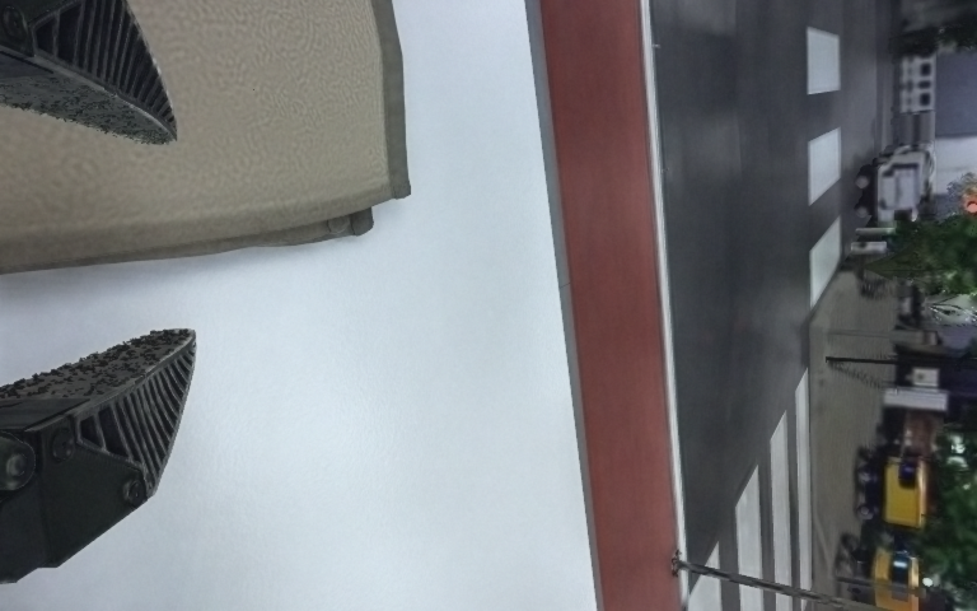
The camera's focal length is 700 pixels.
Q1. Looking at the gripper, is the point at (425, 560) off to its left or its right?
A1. right

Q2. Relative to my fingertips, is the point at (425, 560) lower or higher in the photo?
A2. lower

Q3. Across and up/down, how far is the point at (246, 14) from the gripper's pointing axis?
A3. 0.2 in left / 3.2 in up

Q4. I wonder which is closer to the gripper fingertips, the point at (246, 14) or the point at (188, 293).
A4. the point at (188, 293)

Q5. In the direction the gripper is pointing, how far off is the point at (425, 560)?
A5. 7.7 in

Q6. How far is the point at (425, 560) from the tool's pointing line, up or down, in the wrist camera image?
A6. 7.6 in down

